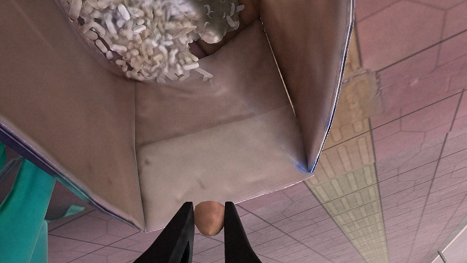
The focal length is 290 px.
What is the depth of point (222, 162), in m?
0.461
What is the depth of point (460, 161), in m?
1.554
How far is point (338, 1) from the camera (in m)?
0.235
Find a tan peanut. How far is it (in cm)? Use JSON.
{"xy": [208, 225], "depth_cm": 11.7}
